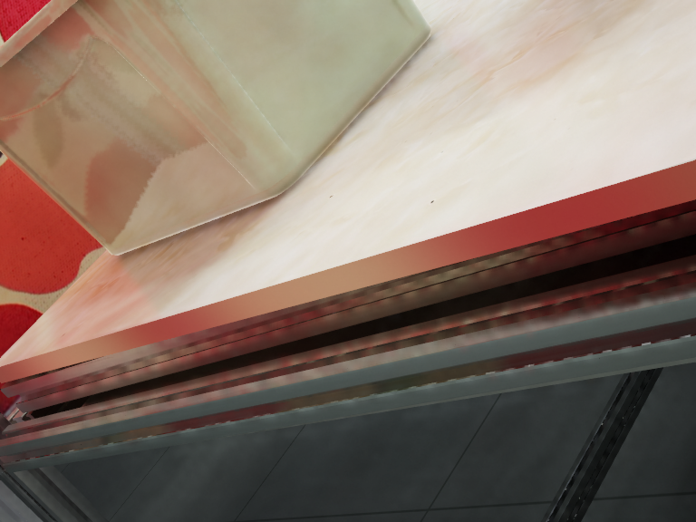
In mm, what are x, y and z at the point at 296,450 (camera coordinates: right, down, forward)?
(-105, 389, 2510)

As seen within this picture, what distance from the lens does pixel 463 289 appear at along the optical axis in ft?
1.993

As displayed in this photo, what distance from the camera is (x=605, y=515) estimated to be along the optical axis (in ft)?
5.411

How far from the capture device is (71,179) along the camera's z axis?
98.3 centimetres

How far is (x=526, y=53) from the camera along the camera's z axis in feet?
2.294

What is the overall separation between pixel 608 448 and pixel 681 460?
0.574 ft

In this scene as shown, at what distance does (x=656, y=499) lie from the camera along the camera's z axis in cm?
160.3

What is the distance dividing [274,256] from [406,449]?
4.981ft

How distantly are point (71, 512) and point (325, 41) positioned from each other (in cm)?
50.6

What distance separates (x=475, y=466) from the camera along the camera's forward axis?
198.2 centimetres

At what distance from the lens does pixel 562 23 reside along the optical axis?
2.295ft

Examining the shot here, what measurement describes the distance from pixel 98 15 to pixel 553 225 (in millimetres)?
386

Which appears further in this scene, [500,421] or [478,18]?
[500,421]

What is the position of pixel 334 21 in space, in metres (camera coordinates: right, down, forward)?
(-0.009, -0.167, 0.854)

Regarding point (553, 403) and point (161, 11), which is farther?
point (553, 403)

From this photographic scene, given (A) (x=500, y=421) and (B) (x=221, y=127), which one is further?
(A) (x=500, y=421)

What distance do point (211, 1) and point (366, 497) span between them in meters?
1.475

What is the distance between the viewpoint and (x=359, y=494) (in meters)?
2.174

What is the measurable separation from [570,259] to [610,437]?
100.6 centimetres

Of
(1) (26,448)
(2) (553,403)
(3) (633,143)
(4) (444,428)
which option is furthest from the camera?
(4) (444,428)

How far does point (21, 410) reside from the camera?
1047 mm

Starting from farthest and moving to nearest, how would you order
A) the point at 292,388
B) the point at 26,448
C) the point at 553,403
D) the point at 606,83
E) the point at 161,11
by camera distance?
the point at 553,403 > the point at 26,448 > the point at 161,11 > the point at 292,388 > the point at 606,83

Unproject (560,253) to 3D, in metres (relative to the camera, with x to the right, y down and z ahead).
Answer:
(0.096, -0.003, 0.552)
